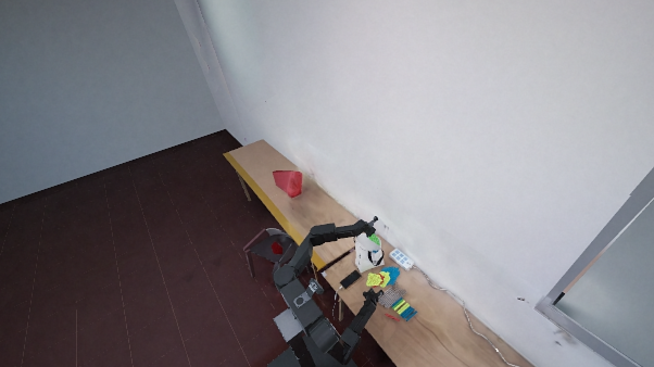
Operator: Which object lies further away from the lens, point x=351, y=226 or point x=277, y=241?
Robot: point x=277, y=241
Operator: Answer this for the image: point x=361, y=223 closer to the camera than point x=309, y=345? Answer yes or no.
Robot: yes
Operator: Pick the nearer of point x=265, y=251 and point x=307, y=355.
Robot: point x=307, y=355
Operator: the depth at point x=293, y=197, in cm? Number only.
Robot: 281
